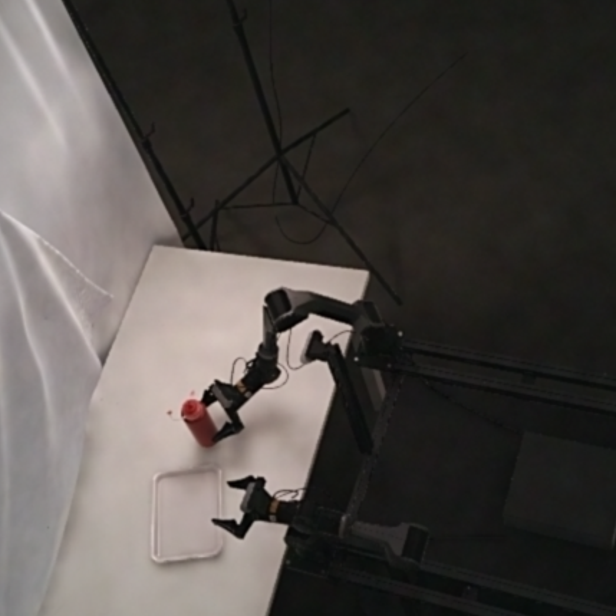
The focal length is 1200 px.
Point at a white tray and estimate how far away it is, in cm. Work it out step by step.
Location: (185, 504)
Edges: (152, 514), (222, 514)
Size in pixels = 222 - 152 = 70 px
Actual size ~ 19.3 cm
Depth = focal length * actual size / size in pixels = 1200 * 19.3 / 70 = 330.9 cm
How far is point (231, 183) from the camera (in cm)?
474.4
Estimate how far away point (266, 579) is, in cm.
300.2
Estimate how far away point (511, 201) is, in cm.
437.6
